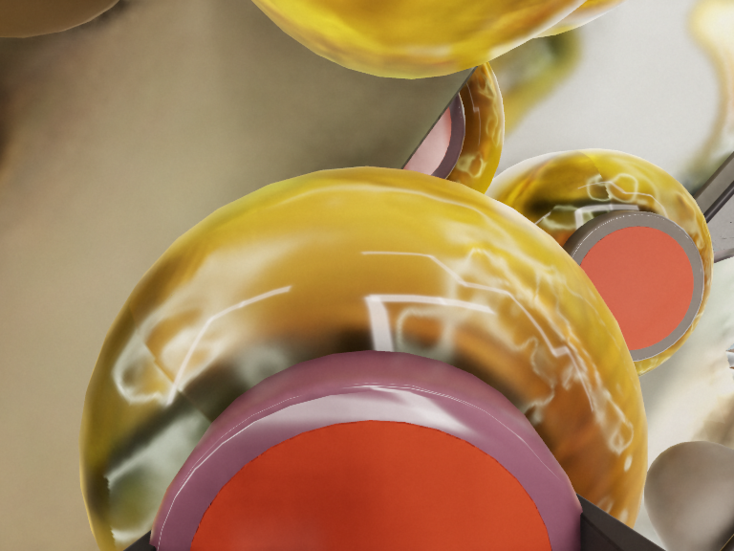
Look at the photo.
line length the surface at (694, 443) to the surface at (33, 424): 0.294 m
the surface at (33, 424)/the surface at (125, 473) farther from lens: The surface at (33, 424)
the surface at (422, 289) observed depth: 0.099 m
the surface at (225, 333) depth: 0.100 m
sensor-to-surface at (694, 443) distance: 0.246 m
